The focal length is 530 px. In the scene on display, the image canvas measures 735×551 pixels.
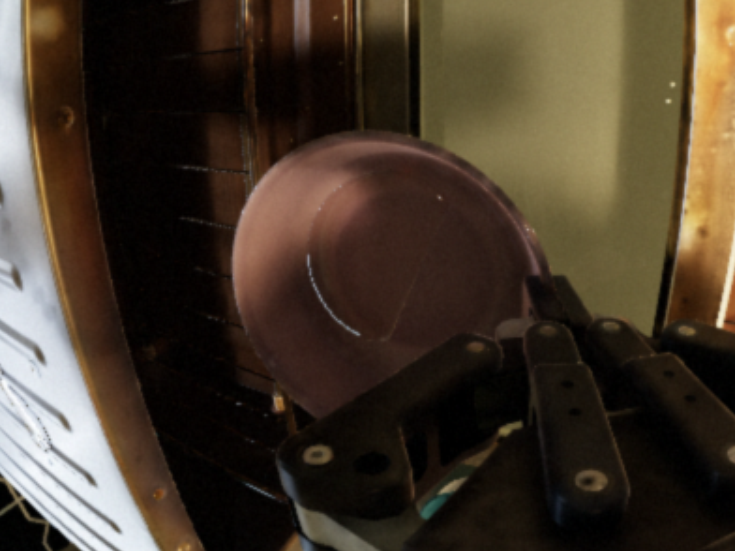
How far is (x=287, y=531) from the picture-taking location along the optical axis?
0.269m

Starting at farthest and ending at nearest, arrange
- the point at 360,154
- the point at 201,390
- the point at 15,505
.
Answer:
the point at 15,505
the point at 201,390
the point at 360,154

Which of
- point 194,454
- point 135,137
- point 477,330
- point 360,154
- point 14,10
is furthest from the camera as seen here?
point 135,137

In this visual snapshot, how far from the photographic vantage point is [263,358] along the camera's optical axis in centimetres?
20.1

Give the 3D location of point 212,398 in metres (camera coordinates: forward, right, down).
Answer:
(0.389, -0.120, 0.095)

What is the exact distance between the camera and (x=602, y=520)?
63 mm

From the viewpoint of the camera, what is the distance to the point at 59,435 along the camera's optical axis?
0.599 feet

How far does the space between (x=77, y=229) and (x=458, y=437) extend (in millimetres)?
117

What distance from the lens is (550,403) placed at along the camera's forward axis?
0.287 ft

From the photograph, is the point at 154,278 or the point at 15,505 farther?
the point at 15,505

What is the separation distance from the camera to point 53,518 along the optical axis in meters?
0.258

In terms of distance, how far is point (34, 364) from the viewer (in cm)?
16.4

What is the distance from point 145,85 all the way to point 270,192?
0.793 ft

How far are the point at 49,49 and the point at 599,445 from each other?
15.3 centimetres

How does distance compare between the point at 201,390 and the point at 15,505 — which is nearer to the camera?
the point at 201,390

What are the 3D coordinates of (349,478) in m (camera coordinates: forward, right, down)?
(0.082, -0.004, 0.033)

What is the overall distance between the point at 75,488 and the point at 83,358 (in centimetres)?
10.2

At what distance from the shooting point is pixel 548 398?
3.51 inches

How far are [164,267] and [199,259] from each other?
0.047m

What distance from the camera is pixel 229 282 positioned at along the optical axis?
0.374 metres

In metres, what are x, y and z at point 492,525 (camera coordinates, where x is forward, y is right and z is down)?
(0.071, 0.017, 0.038)

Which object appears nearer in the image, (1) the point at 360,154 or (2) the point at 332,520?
(2) the point at 332,520

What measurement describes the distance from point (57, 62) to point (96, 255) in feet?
0.183
